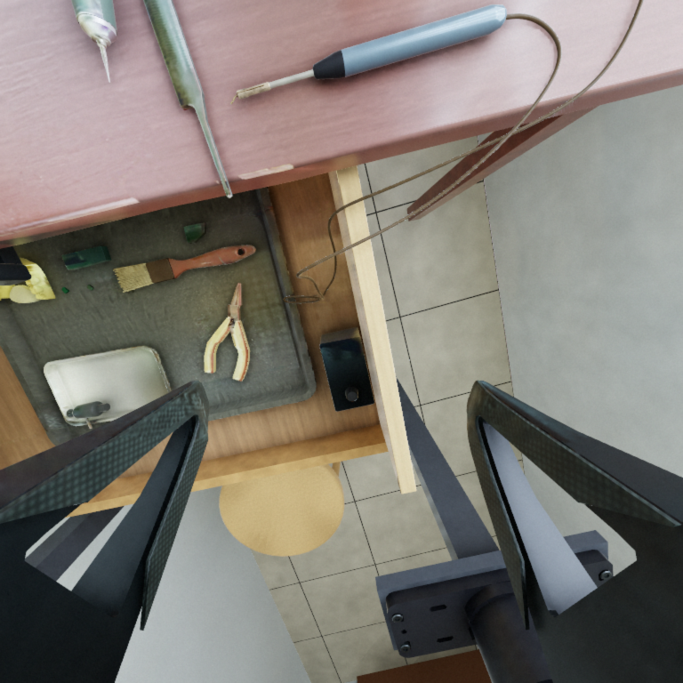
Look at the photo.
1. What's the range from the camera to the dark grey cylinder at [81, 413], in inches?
About 14.5 in.
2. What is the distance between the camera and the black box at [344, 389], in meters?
About 0.337 m.
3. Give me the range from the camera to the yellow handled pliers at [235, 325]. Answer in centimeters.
About 35.9 cm.
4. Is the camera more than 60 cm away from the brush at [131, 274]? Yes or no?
No.
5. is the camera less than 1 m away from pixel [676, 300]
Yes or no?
Yes.
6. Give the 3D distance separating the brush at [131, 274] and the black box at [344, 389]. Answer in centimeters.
About 29.6 cm.
